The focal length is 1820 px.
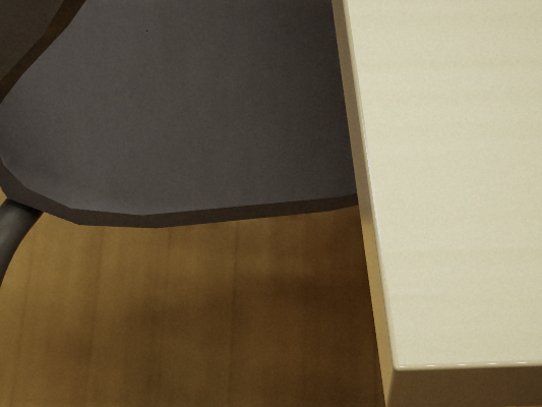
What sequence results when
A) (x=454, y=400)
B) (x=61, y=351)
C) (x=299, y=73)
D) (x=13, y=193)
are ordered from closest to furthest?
(x=454, y=400) → (x=13, y=193) → (x=299, y=73) → (x=61, y=351)

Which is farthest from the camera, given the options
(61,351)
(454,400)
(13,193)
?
(61,351)

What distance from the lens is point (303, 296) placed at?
152.2 cm

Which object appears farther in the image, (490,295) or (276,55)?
(276,55)

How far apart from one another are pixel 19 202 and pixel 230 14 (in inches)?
8.20

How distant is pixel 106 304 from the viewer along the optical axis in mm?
1504

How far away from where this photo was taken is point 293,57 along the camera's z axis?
1125mm

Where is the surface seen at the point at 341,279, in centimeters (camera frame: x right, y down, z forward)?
(5.9, 6.4, 153.6)

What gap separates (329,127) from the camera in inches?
42.41

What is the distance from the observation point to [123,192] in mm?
1040

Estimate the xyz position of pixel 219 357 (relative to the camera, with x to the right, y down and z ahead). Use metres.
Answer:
(-0.042, 0.125, 1.477)

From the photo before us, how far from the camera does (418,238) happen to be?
0.665m

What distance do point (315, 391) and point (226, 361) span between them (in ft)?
0.252

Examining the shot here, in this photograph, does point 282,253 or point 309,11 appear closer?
point 309,11

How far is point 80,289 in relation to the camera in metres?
1.513

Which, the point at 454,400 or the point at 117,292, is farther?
the point at 117,292

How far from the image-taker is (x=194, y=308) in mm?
1507

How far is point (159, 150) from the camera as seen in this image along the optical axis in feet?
3.515

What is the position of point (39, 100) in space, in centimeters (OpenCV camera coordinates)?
(-14.0, -6.2, 109.8)

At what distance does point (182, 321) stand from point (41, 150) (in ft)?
1.504

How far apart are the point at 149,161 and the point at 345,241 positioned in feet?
1.705

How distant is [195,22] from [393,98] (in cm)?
46.3

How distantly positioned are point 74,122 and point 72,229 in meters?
0.473
